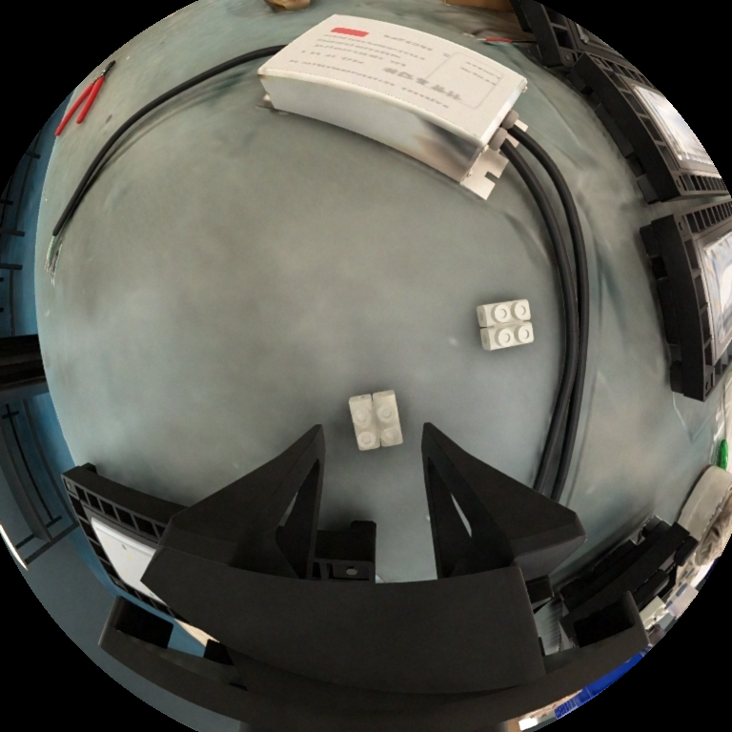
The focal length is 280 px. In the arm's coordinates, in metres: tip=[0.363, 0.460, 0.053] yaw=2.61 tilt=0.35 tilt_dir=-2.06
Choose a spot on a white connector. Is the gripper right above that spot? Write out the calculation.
White connector: pixel (498, 315)
Where the gripper would land: (373, 429)
Error right in the image: about 0.055 m
Error up in the image: about 0.050 m
Image right, in the arm's axes = (cos(yaw), sin(yaw)) = (cos(2.61), sin(2.61)) = (-0.862, 0.507)
Image up, in the arm's axes = (-sin(yaw), cos(yaw)) = (-0.507, -0.862)
Move = error right * image right + error up * image up = 0.055 * (-0.862, 0.507) + 0.050 * (-0.507, -0.862) = (-0.073, -0.015) m
Target = tip + move = (0.363, 0.460) + (-0.073, -0.015) = (0.290, 0.445) m
Length of the move = sqrt((-0.073)^2 + (-0.015)^2) = 0.075 m
Lined up (within 0.02 m)? 0.075 >= 0.02, so no
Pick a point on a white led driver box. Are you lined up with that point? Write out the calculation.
White led driver box: pixel (418, 108)
Where the gripper would land: (373, 429)
Error right in the image: about 0.023 m
Error up in the image: about 0.139 m
Image right, in the arm's axes = (cos(yaw), sin(yaw)) = (cos(2.61), sin(2.61)) = (-0.862, 0.507)
Image up, in the arm's axes = (-sin(yaw), cos(yaw)) = (-0.507, -0.862)
Move = error right * image right + error up * image up = 0.023 * (-0.862, 0.507) + 0.139 * (-0.507, -0.862) = (-0.090, -0.108) m
Target = tip + move = (0.363, 0.460) + (-0.090, -0.108) = (0.273, 0.352) m
Length of the move = sqrt((-0.090)^2 + (-0.108)^2) = 0.141 m
Lined up (within 0.02 m)? 0.141 >= 0.02, so no
